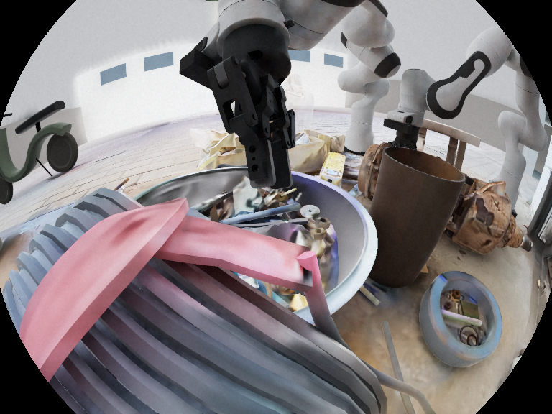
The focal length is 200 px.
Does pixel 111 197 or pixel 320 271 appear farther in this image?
pixel 320 271

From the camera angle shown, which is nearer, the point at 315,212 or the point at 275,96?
the point at 275,96

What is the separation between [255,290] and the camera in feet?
0.246

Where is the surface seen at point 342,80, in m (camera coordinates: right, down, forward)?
(0.293, -0.556, 0.717)

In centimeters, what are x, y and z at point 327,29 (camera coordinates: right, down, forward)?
(7.5, -26.0, 20.0)

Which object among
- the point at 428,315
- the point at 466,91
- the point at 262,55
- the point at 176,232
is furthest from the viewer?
the point at 466,91

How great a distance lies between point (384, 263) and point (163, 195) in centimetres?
36.1

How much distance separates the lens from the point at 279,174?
0.191 m

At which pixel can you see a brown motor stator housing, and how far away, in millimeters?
[414,206], 195 millimeters

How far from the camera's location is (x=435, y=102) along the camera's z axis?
32.3 centimetres

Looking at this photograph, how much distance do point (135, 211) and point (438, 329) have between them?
12.19 inches

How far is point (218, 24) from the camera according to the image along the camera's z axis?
0.152m

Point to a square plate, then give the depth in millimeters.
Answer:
[471, 308], 173 millimeters

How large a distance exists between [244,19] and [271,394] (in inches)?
10.44

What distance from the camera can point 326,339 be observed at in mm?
68

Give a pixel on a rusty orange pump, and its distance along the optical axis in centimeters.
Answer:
(491, 206), 22.4 centimeters

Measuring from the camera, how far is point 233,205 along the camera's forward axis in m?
0.313

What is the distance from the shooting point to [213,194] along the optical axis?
0.358 metres

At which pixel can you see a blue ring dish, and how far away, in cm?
[436,333], 15.2 cm

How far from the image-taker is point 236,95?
0.414 ft

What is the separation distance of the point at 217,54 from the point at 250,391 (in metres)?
0.290
